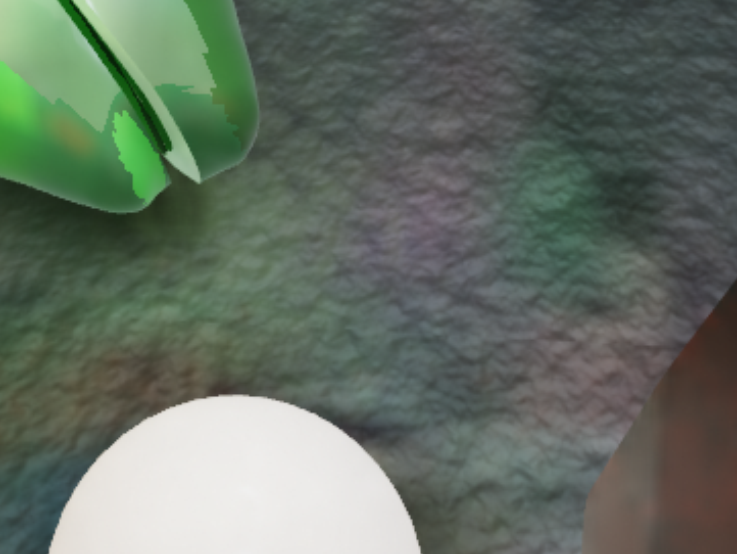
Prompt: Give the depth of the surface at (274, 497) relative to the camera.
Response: 14.2 cm.

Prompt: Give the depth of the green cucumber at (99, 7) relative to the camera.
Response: 16.4 cm.

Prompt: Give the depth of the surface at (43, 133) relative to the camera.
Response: 16.9 cm.

